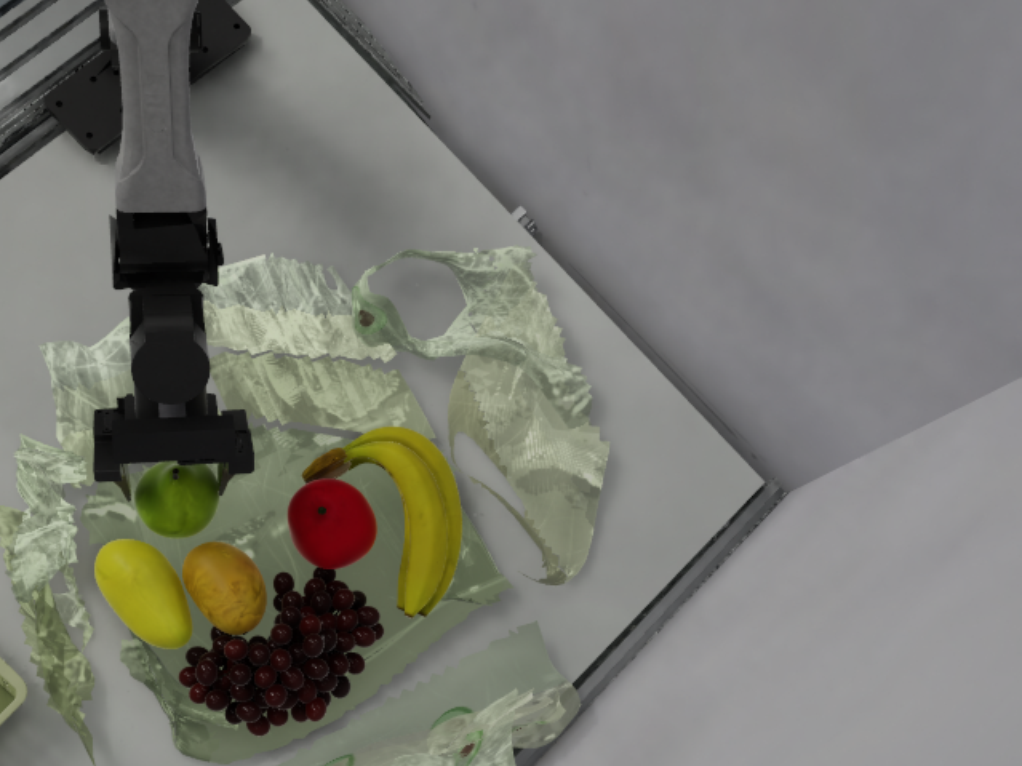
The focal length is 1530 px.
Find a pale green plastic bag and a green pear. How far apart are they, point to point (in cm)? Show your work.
Pale green plastic bag: at (288, 389), depth ≈ 140.4 cm
Green pear: at (173, 491), depth ≈ 128.8 cm
Gap in the image plane ≈ 11.7 cm
Depth gap = 140.4 − 128.8 = 11.6 cm
Distance = √(gap in the image plane² + depth gap²) = √(11.7² + 11.6²) = 16.5 cm
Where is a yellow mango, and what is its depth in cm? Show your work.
Position in the image: (162, 616)
Edge pixels: (112, 542), (182, 647)
Size in pixels = √((182 − 112)² + (647 − 542)²) = 126 px
Real size ≈ 10.8 cm
Depth = focal length × real size ÷ size in pixels = 1530 × 10.8 ÷ 126 = 131.1 cm
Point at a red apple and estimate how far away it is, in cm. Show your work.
Position in the image: (328, 515)
Edge pixels: (310, 481), (351, 564)
Size in pixels = √((351 − 310)² + (564 − 481)²) = 93 px
Real size ≈ 8.2 cm
Depth = focal length × real size ÷ size in pixels = 1530 × 8.2 ÷ 93 = 134.9 cm
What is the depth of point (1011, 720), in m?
0.61
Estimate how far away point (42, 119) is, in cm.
144.0
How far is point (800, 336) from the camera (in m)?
1.32
